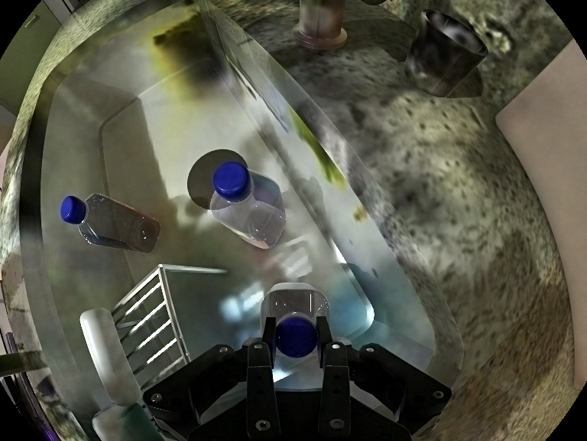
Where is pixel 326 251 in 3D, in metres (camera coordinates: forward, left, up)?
(0.334, -0.049, -0.045)

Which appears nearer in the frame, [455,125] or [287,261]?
[455,125]

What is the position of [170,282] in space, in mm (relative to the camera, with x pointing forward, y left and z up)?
(325, 198, -99)

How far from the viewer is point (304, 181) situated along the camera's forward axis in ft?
1.090

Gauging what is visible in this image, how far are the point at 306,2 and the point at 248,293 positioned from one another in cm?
34.8

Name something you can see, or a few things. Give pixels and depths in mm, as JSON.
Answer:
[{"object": "upright water bottle", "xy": [241, 217], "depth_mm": 201}, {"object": "metal rack", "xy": [176, 331], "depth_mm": 141}, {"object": "dark container", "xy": [434, 37], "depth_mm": 100}]

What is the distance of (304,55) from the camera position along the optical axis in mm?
155

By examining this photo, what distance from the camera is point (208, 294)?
32.2 cm

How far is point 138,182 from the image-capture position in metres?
0.364

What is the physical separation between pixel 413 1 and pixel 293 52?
0.165 metres

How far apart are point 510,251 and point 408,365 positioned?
0.121 meters

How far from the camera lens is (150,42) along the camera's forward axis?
12.35 inches

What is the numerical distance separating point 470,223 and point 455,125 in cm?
8.0

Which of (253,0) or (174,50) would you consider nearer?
(253,0)

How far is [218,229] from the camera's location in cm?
34.4

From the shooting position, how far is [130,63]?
325 mm

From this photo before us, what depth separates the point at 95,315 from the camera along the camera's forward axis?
4.61 inches

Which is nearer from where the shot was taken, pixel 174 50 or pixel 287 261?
pixel 287 261
